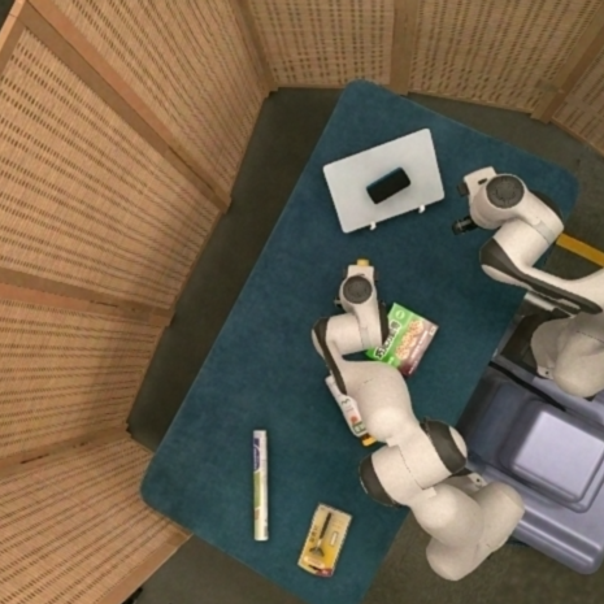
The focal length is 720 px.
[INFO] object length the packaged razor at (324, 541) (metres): 0.19
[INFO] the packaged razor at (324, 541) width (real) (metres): 0.10
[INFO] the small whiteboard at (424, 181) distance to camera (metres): 1.97
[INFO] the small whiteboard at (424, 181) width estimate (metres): 0.30
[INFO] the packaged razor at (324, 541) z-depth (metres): 2.02
